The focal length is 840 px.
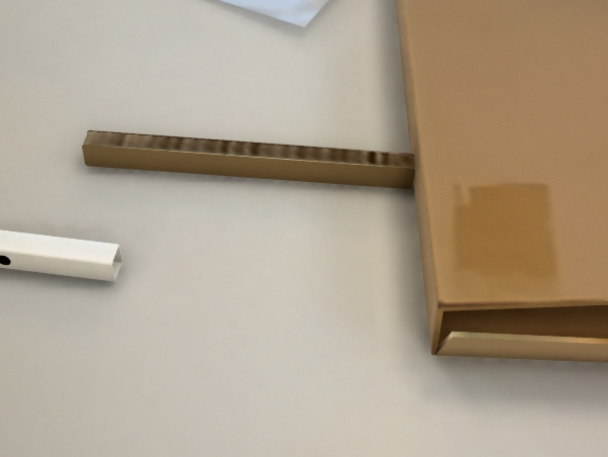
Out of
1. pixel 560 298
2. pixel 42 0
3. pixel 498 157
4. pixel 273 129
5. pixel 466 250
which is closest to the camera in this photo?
pixel 560 298

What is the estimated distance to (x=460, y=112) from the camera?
512 millimetres

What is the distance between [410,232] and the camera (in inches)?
19.58

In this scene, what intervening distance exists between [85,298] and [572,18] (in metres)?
0.375

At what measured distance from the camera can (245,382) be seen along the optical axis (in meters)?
0.418

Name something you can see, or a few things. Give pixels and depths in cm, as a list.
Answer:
- cardboard strip [400,177]: 51.7 cm

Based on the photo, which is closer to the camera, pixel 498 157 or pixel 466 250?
pixel 466 250

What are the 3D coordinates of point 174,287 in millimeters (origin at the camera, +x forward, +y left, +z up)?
(459, 71, -32)

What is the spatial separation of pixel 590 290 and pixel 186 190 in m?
0.243

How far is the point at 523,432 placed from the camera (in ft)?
1.326

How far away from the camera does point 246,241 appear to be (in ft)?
1.595

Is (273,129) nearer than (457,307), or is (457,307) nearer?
(457,307)

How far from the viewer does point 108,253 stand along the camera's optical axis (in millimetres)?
453

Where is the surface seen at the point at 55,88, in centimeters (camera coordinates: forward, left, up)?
(58.0, 17.1, 9.6)

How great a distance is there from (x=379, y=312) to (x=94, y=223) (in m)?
0.174

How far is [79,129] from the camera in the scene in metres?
0.550

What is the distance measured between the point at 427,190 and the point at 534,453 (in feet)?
0.496

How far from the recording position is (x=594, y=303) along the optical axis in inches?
15.83
